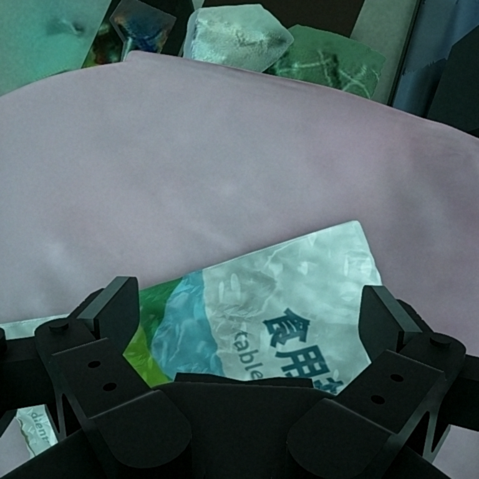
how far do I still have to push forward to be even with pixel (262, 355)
2.7 cm

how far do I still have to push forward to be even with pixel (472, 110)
28.7 cm

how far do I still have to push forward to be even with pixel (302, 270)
4.2 cm

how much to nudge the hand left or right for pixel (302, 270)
2.6 cm to the right

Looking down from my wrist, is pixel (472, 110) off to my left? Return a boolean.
False

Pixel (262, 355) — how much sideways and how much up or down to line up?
0.6 cm to the right and 4.3 cm down

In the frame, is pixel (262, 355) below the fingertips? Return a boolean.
True

